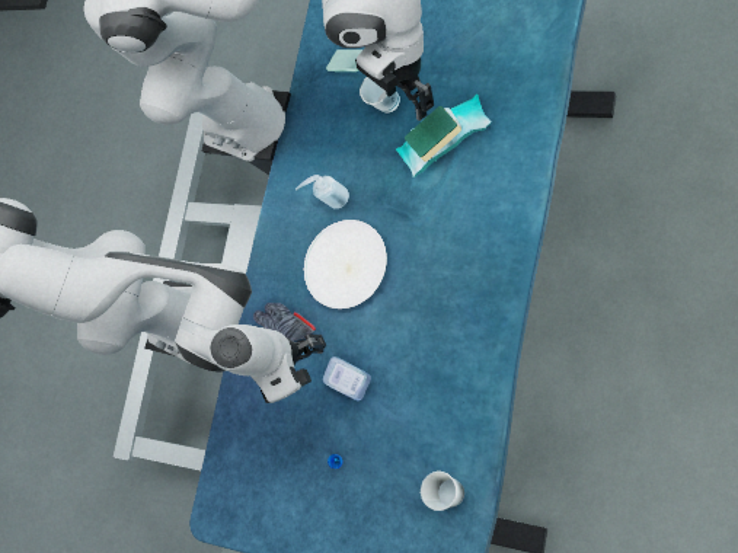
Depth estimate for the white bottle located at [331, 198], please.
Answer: approximately 2.23 m
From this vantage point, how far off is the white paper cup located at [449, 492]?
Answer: approximately 2.01 m
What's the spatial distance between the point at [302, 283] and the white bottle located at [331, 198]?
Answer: approximately 0.20 m
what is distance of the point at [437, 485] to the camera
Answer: approximately 2.01 m
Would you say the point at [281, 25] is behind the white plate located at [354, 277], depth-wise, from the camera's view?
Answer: yes
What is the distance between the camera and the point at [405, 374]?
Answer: approximately 2.12 m
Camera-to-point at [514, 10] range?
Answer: approximately 2.22 m
